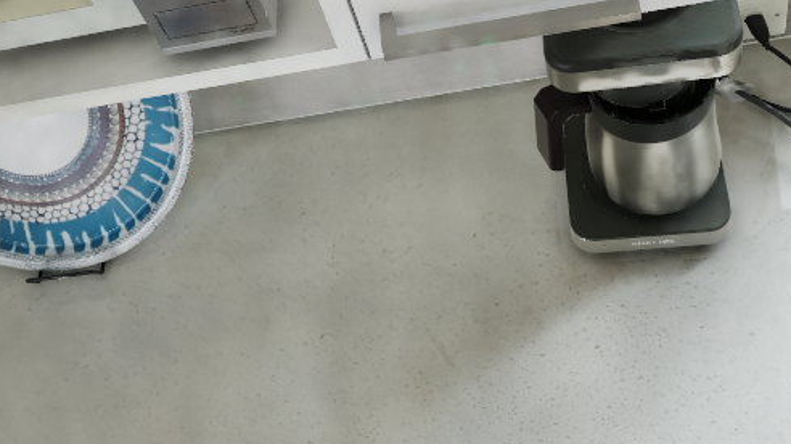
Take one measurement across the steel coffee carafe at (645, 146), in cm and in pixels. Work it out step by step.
Physical span ≈ 18.9 cm
Opposite edges: (538, 151), (721, 144)
Apparent span = sqrt((721 - 538)^2 + (151 - 144)^2) = 183 px
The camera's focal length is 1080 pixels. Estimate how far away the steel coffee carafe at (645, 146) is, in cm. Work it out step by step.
Distance = focal length * physical span / apparent span = 1080 * 18.9 / 183 = 111.5 cm
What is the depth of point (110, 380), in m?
1.261
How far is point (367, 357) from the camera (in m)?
1.196
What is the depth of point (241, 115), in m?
1.425
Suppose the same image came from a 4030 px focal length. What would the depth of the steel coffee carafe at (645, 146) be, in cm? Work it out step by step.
Distance = focal length * physical span / apparent span = 4030 * 18.9 / 183 = 416.2 cm
